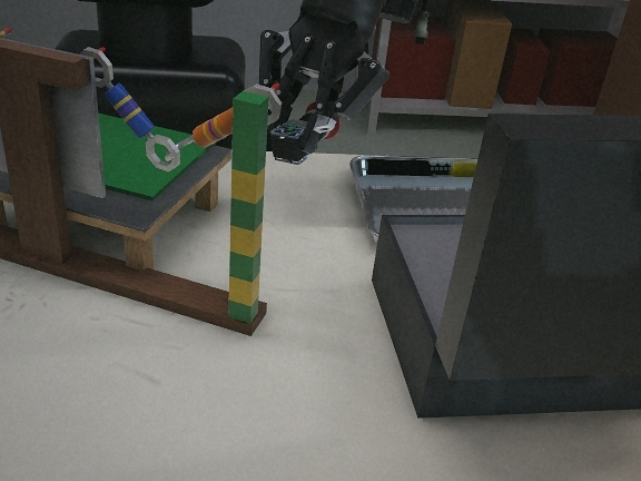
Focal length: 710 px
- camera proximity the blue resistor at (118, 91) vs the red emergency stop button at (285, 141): the blue resistor
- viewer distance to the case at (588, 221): 16.0 in
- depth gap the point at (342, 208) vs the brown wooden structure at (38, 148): 8.2 in
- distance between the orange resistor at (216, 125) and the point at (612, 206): 11.1 in
